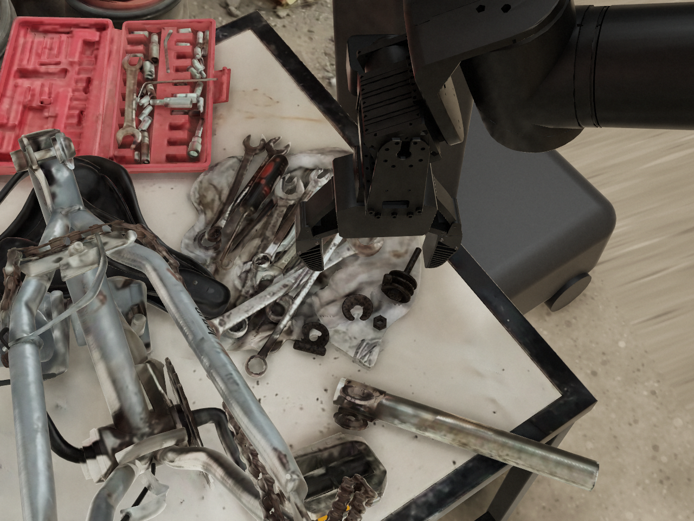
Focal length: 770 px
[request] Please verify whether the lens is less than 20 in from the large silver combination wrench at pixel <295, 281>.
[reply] No.
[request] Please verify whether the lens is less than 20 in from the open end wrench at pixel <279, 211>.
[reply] No.
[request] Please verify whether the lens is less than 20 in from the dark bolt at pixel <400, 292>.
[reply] No.
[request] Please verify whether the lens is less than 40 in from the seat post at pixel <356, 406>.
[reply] Yes.
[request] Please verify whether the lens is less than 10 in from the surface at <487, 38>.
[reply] No.
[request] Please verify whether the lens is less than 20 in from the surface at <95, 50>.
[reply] No.
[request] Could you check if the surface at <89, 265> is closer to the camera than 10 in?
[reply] No.
